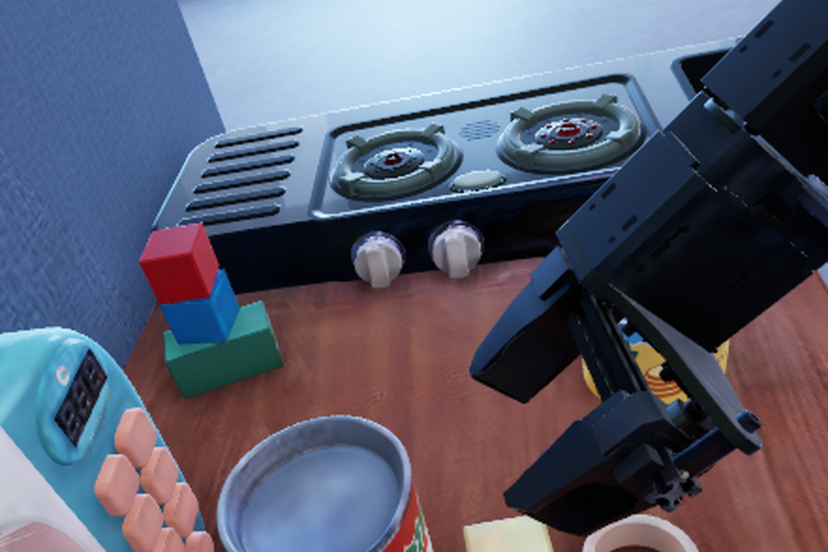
the stove knob at (455, 252) how wide
(Unit: cm)
~2.9 cm.
From this vantage point, how far off is the ring at (652, 537), in cm?
~29.0 cm.
I'd like to know the width of the red cube at (181, 256). (Unit: cm)
~4.0 cm.
how far apart the red cube at (181, 256) and the blue cube at (199, 320)
(Unit: cm)
~4.0 cm.
